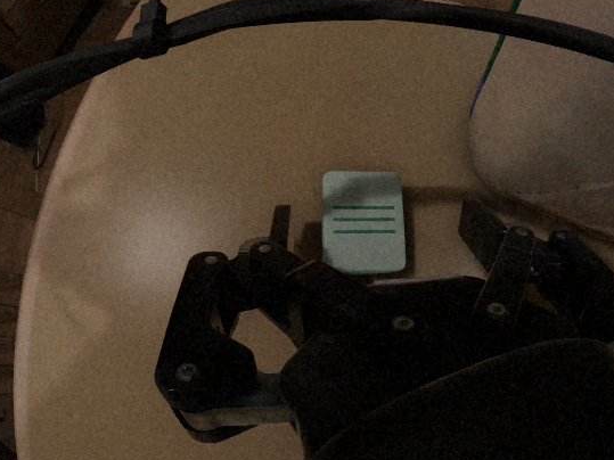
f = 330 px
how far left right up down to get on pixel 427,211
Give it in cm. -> 3.2 cm to the right / 0.7 cm down.
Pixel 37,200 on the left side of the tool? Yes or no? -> Yes.
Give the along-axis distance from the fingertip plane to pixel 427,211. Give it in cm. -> 0.7 cm.
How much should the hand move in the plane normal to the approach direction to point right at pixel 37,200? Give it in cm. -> 36.2 cm to the left / 4.4 cm down.
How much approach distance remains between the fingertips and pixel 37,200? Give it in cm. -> 12.5 cm.
